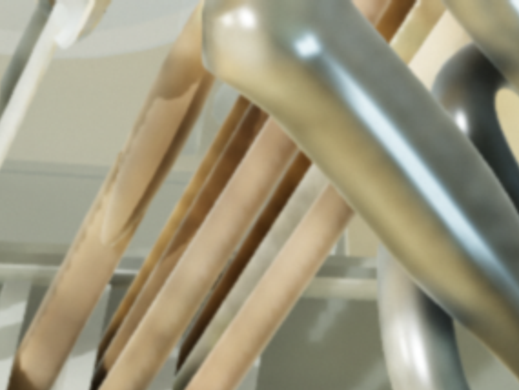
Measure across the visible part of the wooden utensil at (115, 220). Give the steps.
Actual span ≈ 1.0 cm
Opposite edges: (90, 207), (136, 231)
Apparent span = √((136 − 90)² + (231 − 207)²) = 52 px
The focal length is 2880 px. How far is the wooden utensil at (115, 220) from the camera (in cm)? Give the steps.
Distance = focal length × actual span / apparent span = 2880 × 1.0 / 52 = 55.4 cm
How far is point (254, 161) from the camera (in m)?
0.51
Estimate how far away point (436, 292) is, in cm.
39.3
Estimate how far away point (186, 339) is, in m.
0.57
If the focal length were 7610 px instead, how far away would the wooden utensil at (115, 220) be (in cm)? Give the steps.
Distance = focal length × actual span / apparent span = 7610 × 1.0 / 52 = 146.3 cm
